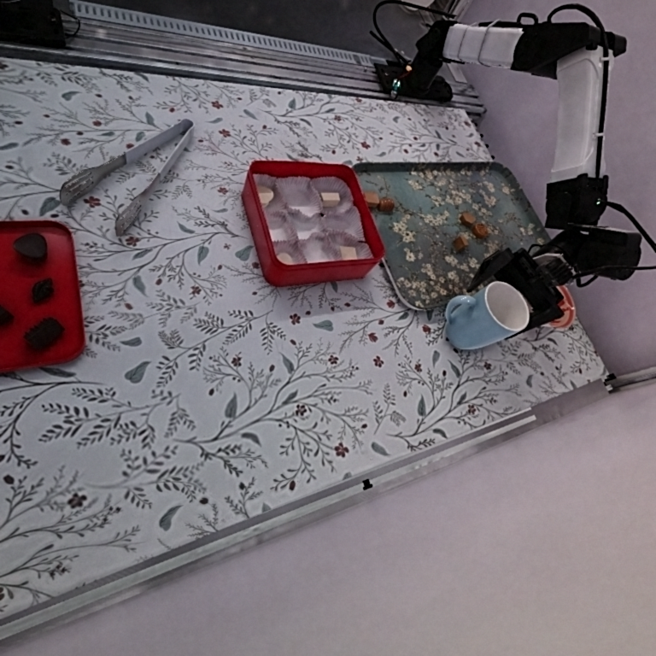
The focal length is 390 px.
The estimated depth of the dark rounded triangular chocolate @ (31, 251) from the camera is 18 inches.
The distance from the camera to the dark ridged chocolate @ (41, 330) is 17 inches.
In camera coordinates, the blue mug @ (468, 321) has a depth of 24 inches.
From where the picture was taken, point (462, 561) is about 9 inches away.
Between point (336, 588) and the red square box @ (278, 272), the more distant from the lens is the red square box @ (278, 272).
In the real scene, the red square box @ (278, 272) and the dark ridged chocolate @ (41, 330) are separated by 11 inches, point to point.
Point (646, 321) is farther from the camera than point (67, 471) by 14 inches.
